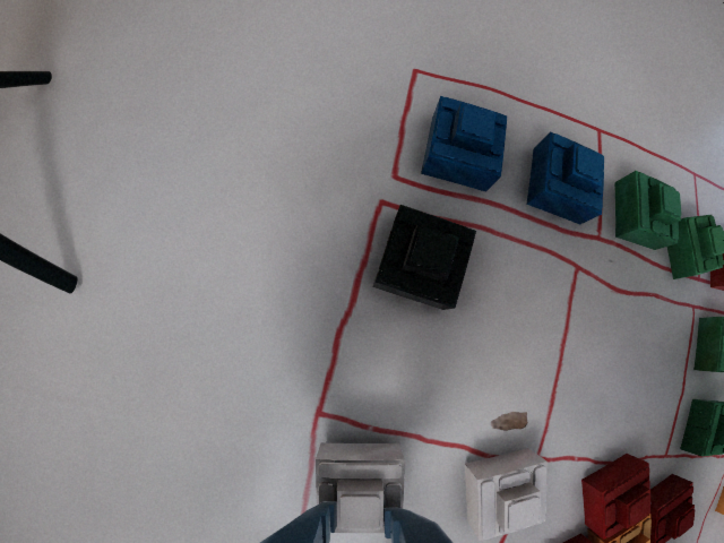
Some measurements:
Operator: Compute the left/right, up/down and forward/back components of the move to the blue block at pixel (x=558, y=188), in the hand frame.
Robot: Right 80 millimetres, up 123 millimetres, forward 11 millimetres.
Operator: How far left/right must the TCP travel to sit in line with the red block at pixel (x=610, y=485)?
Robot: Right 113 millimetres.
Operator: How far away along the pointing direction is the green block at pixel (x=656, y=204) from the gripper fingertips?
Robot: 8 millimetres.
Operator: The green block at pixel (x=656, y=204): how far above or below the gripper axis, as the wrist camera sees it?
Robot: Up 120 millimetres.
